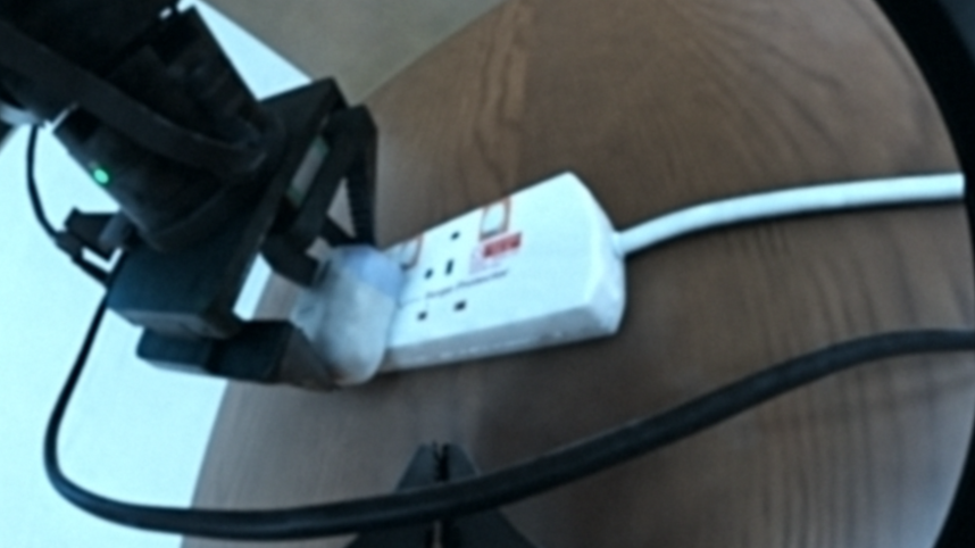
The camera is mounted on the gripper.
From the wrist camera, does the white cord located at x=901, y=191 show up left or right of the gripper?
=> right
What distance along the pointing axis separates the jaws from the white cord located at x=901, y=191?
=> approx. 14 mm
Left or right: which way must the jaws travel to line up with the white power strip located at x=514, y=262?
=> right
